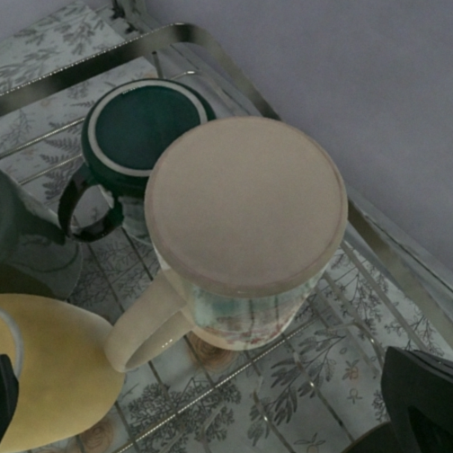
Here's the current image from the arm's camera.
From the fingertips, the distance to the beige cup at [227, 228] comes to 2.1in.
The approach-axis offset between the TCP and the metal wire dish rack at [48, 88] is 6.5in.
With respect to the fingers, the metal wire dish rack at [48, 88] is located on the left.
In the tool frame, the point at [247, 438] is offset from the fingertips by 0.7in to the right, 6.0in down and 4.8in forward.
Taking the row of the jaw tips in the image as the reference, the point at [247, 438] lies below it.
